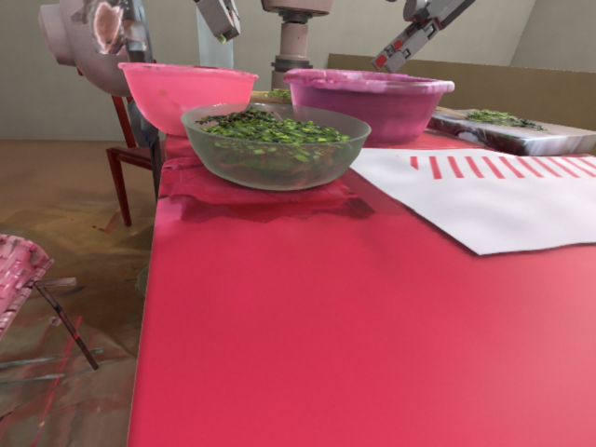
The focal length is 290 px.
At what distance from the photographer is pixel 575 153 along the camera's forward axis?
24.95 inches

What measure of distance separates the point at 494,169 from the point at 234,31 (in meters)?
0.481

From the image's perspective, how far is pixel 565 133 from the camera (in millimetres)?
618

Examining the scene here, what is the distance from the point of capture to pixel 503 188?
0.405m

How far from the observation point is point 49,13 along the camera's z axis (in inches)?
27.01

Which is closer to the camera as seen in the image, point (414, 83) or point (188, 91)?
point (188, 91)

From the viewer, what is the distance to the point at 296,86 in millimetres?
593

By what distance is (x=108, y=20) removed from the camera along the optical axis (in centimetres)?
68.1

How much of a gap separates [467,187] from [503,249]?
0.490ft

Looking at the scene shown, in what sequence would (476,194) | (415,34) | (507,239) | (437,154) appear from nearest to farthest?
1. (507,239)
2. (476,194)
3. (437,154)
4. (415,34)

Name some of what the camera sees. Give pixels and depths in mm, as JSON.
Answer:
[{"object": "white sheet", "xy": [460, 205], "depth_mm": 345}, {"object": "red chair", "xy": [142, 157], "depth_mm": 1268}, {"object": "grey wooden cutting board", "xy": [508, 138], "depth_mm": 589}]

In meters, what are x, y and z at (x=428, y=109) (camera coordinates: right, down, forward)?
(0.250, -0.219, 0.576)

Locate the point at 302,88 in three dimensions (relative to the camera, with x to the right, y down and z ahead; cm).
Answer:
(0.6, -26.7, 57.7)

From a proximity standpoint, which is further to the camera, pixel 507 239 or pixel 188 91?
pixel 188 91

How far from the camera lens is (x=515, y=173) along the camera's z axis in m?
0.474

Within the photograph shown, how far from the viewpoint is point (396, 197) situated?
14.04 inches

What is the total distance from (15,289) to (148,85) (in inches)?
19.62

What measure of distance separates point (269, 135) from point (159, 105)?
0.225 metres
